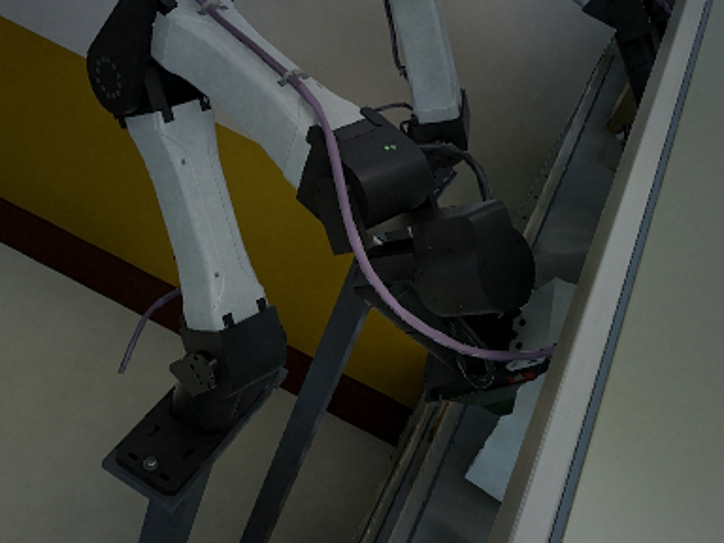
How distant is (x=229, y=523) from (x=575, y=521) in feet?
6.916

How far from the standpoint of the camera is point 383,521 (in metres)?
1.663

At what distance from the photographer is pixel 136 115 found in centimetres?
85.6

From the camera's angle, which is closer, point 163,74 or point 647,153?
point 647,153

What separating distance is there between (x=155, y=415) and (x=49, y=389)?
1.620 m

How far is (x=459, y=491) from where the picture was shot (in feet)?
3.450

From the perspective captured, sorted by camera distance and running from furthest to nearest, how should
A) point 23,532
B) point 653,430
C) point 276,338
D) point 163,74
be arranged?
point 23,532
point 276,338
point 163,74
point 653,430

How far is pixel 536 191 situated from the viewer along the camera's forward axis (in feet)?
6.677

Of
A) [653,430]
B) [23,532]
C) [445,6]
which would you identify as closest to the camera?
[653,430]

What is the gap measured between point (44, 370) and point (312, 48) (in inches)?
42.13

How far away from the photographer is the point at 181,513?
1.098m

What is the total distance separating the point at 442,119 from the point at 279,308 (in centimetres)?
138.8

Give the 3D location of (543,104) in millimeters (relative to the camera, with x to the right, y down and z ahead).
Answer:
(347, -318, 1983)

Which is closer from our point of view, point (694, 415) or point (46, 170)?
point (694, 415)

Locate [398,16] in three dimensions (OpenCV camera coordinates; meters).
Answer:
(0.041, -0.285, 1.156)

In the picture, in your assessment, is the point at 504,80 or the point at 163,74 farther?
the point at 504,80

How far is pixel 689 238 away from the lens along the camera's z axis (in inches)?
20.81

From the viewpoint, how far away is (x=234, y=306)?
2.954ft

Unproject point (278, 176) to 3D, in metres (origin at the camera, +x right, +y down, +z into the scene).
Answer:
(-0.188, -0.213, 2.317)

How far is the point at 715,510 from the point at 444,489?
65.8 cm

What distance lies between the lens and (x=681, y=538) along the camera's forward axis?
0.390 m

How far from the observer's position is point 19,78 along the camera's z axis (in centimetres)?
242.2

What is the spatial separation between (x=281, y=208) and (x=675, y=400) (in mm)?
1963
